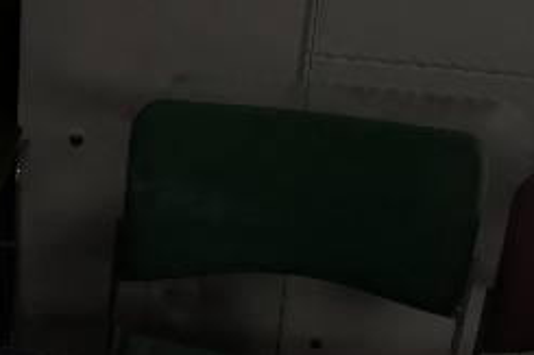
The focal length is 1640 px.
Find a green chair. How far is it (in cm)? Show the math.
Location: (205, 199)
Opposite edges: (113, 252), (468, 298)
Apparent size = sqrt((468 - 113)**2 + (298 - 252)**2) = 358 px
Physical size ~ 48.3 cm
Depth = focal length * physical size / apparent size = 1640 * 48.3 / 358 = 221.3 cm
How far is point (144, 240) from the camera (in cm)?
222.5
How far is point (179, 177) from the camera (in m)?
2.165
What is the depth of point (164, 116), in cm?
212.8
